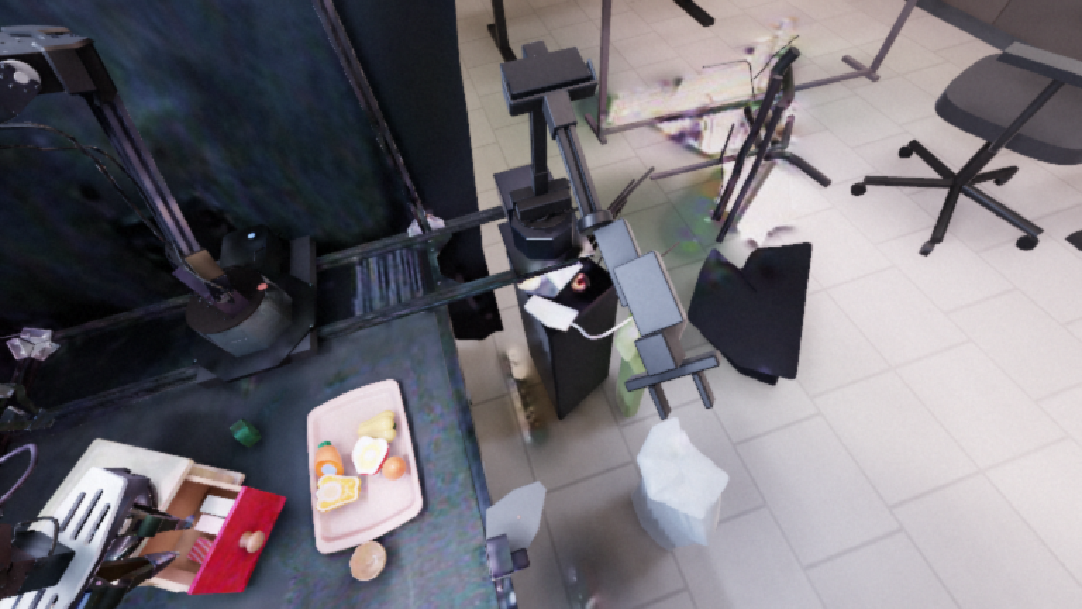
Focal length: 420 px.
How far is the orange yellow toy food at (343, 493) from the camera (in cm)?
55.4
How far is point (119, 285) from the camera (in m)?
0.794
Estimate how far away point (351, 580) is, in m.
0.548
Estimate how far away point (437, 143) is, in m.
0.749
